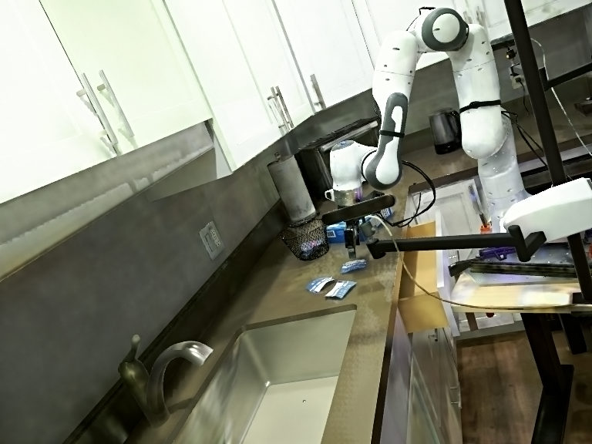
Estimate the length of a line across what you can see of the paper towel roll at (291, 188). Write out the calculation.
Physical span ≈ 12.9 cm
Edge pixels: (279, 194), (305, 183)
Apparent span = √((305 - 279)² + (194 - 183)²) = 28 px
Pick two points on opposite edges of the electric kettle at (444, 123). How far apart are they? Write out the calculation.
Physical span ≈ 18.5 cm
Edge pixels: (442, 108), (449, 145)
Apparent span = √((449 - 442)² + (145 - 108)²) = 38 px
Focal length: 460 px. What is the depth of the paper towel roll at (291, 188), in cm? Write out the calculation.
Depth = focal length × physical span / apparent span = 460 × 12.9 / 28 = 211.9 cm
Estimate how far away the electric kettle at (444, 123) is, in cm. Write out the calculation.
Depth = focal length × physical span / apparent span = 460 × 18.5 / 38 = 223.9 cm
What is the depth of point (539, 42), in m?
2.274
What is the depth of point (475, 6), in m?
2.020
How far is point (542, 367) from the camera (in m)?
1.721
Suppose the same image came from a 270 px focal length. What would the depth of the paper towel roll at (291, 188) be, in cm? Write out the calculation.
Depth = focal length × physical span / apparent span = 270 × 12.9 / 28 = 124.4 cm
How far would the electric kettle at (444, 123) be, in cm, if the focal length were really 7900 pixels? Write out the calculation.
Depth = focal length × physical span / apparent span = 7900 × 18.5 / 38 = 3846.1 cm
